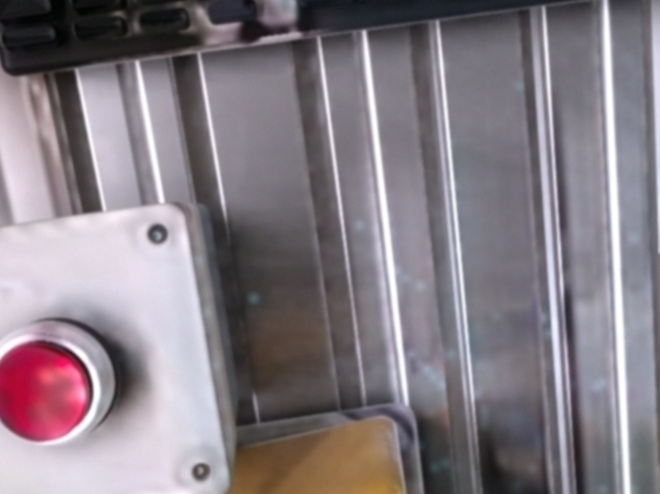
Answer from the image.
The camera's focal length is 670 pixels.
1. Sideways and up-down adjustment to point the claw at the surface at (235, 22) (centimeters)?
Shift it 2.2 centimetres to the left and 7.3 centimetres up.
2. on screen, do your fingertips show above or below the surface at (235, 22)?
In the image, the fingertips are below the surface at (235, 22).
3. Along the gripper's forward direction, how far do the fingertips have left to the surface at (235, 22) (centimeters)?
Approximately 11.5 centimetres.
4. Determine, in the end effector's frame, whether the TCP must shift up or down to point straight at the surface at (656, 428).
For pointing at the surface at (656, 428), the required vertical shift in the end effector's frame is down.
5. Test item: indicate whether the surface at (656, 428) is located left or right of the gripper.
For the surface at (656, 428), it's right.
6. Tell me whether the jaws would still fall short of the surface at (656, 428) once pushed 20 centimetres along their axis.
No
